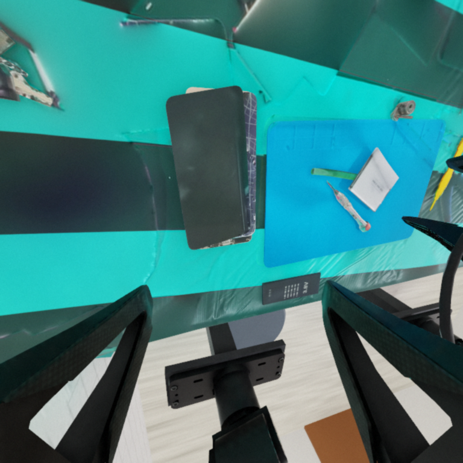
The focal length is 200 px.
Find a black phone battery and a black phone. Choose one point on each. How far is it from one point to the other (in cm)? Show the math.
Black phone battery: at (270, 295), depth ~ 31.5 cm
Black phone: at (219, 161), depth ~ 20.4 cm
Difference across the image ~ 19.0 cm
Depth difference = 31.5 - 20.4 = 11.1 cm
Total distance = sqrt(difference across the image**2 + depth difference**2) = sqrt(19.0**2 + 11.1**2) = 22.0 cm
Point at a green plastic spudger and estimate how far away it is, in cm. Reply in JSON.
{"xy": [348, 175], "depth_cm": 26.6}
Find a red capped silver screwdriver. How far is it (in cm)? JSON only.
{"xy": [345, 204], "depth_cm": 28.4}
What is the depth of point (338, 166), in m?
0.266
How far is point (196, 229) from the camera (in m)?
0.224
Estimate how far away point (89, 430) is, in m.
0.068
